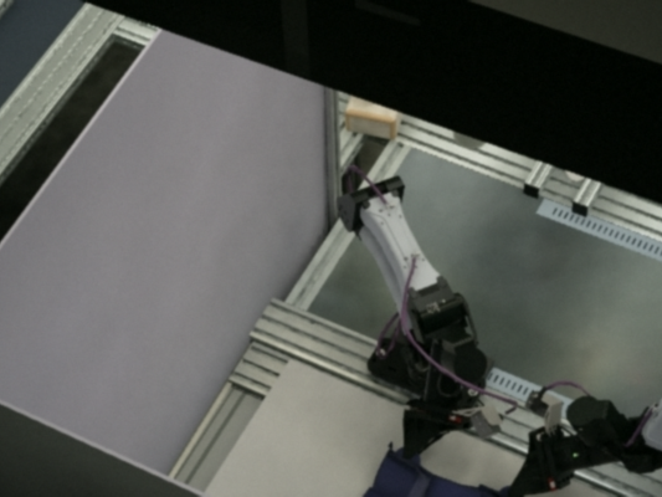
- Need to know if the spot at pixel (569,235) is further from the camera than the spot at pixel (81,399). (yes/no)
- yes
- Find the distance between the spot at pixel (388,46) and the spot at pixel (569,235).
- 2.31 metres
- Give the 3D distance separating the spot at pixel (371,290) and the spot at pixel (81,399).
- 0.81 metres
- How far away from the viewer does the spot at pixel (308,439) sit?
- 3.34 metres
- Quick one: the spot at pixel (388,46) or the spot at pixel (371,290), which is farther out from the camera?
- the spot at pixel (371,290)
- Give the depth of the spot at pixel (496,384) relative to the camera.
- 3.40 metres
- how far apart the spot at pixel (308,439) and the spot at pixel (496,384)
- 0.34 metres
